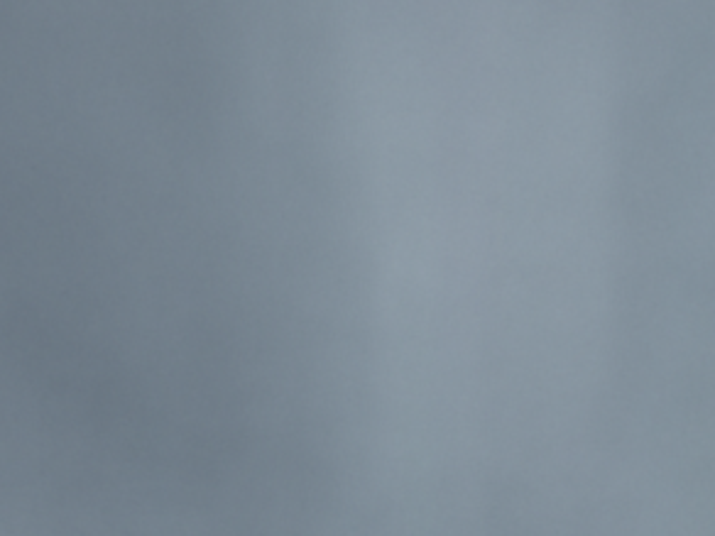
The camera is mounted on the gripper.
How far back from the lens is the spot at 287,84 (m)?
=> About 0.101 m.
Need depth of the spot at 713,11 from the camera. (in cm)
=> 9.9 cm from the camera.
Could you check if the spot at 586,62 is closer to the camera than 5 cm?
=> No
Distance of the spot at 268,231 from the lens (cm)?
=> Around 10.3 cm.
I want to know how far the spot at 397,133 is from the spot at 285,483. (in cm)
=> 1.8 cm or so.
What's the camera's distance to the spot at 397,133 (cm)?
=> Estimated at 10.1 cm.
